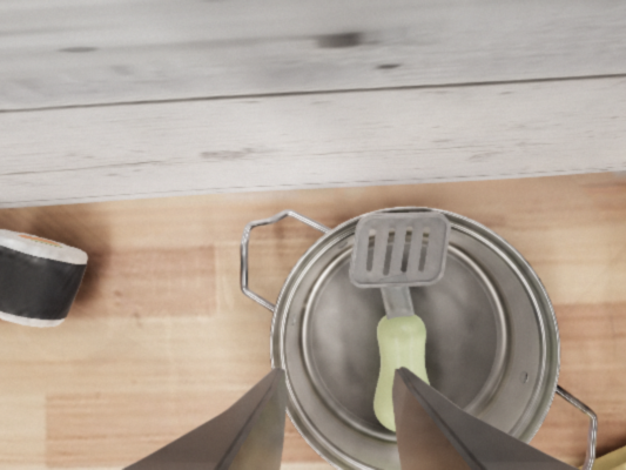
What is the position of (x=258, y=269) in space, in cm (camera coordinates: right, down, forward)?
(-2.2, 1.4, 20.5)

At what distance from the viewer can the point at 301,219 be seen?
17.9cm

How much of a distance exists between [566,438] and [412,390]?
5.02 inches

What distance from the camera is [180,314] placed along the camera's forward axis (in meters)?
0.206

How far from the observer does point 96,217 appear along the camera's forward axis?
211 mm

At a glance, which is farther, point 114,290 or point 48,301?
point 114,290

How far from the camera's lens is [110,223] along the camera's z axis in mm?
211

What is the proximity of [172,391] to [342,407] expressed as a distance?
69mm

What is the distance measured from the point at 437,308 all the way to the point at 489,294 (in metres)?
0.021

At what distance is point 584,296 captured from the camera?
0.635 feet

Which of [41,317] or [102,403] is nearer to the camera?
[41,317]

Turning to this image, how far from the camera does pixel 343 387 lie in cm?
19.8

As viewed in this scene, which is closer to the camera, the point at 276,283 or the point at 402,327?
the point at 402,327

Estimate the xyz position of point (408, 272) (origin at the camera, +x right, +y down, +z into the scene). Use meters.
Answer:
(0.033, 0.013, 0.173)

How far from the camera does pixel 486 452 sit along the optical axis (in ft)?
0.222

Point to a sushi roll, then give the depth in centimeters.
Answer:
(45,281), 18.5 centimeters

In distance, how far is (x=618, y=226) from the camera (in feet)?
0.636

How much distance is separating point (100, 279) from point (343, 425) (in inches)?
4.53
